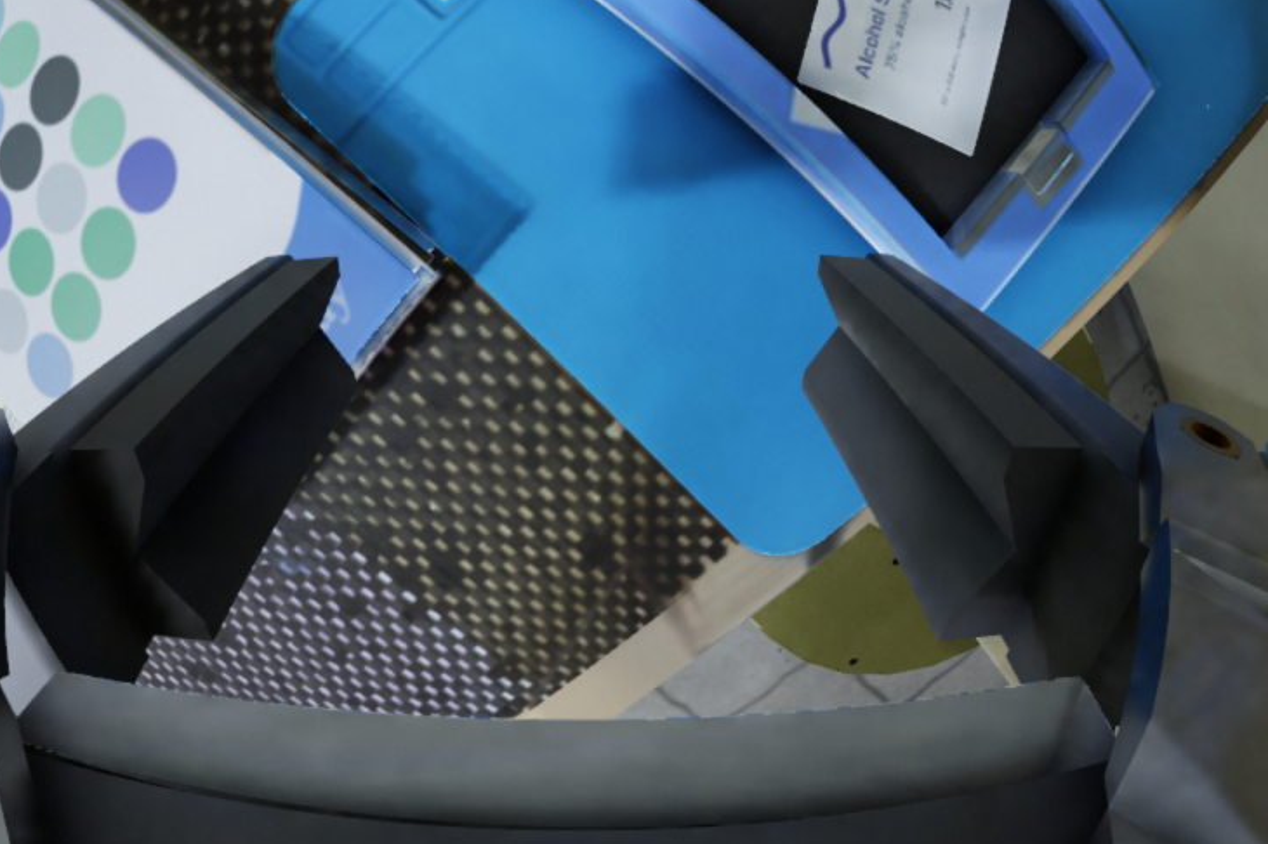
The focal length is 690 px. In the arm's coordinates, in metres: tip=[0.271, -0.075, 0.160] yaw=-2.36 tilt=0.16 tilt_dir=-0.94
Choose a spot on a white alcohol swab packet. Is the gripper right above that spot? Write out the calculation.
White alcohol swab packet: pixel (923, 73)
Going straight down, the gripper lands at: (576, 255)
Offset right in the image ~ 0.086 m
Offset up in the image ~ 0.053 m
Image right, in the arm's axes = (cos(yaw), sin(yaw)) = (cos(-2.36), sin(-2.36)) = (-0.710, -0.704)
Image up, in the arm's axes = (-sin(yaw), cos(yaw)) = (0.704, -0.710)
Move = offset right * image right + offset up * image up = 0.086 * (-0.710, -0.704) + 0.053 * (0.704, -0.710) = (-0.024, -0.098) m
New position = tip + move = (0.271, -0.075) + (-0.024, -0.098) = (0.247, -0.173) m
Length of the move = sqrt((-0.024)**2 + (-0.098)**2) = 0.101 m
Lined up (within 0.02 m)? 0.101 >= 0.02, so no
